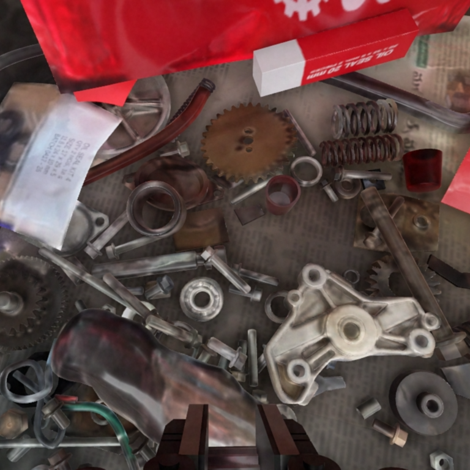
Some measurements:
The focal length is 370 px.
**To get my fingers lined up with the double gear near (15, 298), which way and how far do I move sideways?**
129 mm to the left

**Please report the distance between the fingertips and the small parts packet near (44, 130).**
238 mm

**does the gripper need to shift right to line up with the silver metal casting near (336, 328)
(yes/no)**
Yes

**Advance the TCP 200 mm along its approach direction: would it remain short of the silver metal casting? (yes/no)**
No

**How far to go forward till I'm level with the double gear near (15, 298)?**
105 mm

